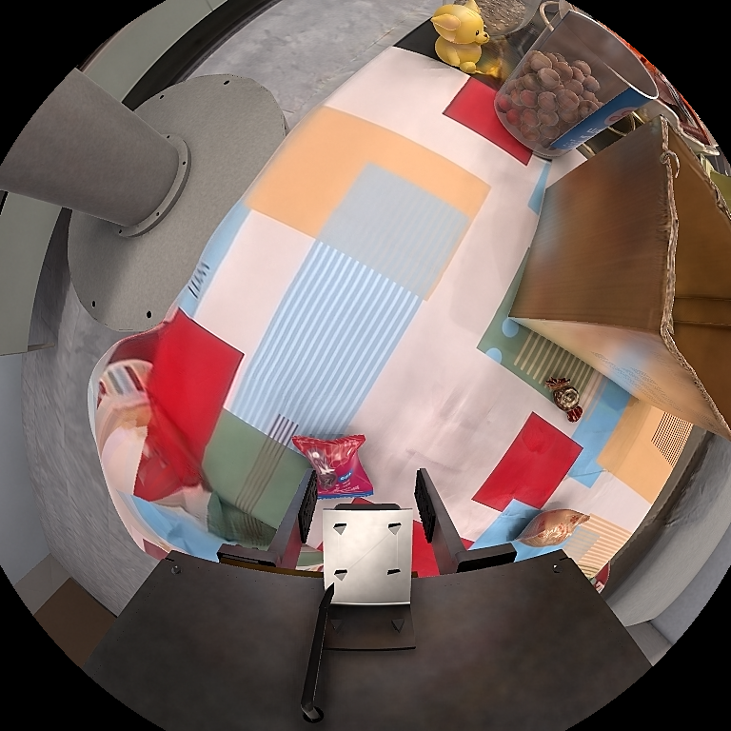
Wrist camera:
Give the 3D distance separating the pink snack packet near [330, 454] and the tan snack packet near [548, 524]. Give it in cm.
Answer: 23.6 cm
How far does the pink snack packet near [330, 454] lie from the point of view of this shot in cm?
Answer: 21.5 cm
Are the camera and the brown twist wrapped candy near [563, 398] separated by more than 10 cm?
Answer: yes
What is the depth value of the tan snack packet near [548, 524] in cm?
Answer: 22.1 cm
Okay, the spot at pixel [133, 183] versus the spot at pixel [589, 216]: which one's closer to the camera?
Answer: the spot at pixel [589, 216]
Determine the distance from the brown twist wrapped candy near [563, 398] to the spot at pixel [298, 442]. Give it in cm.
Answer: 24.4 cm
